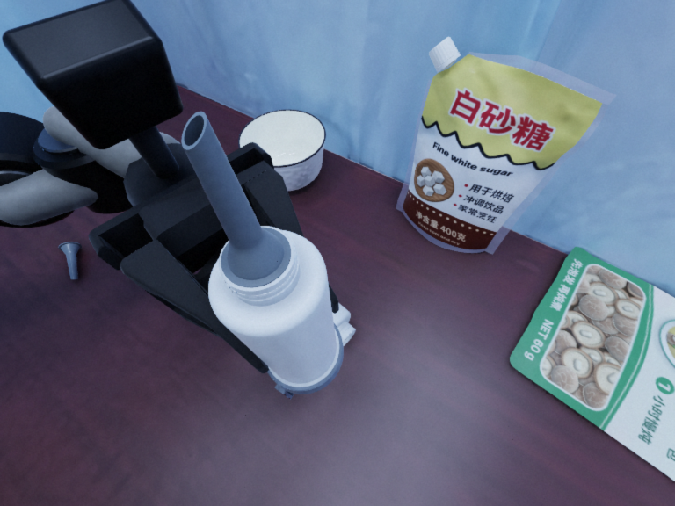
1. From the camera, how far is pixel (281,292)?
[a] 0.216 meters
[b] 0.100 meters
b
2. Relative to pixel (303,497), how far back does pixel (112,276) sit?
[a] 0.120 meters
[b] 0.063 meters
a
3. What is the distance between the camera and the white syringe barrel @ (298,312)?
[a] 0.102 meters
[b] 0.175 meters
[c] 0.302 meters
a
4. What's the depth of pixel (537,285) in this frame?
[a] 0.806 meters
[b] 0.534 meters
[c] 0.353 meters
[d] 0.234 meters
c
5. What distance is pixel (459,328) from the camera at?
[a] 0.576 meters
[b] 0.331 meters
b
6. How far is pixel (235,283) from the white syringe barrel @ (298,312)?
0.023 meters
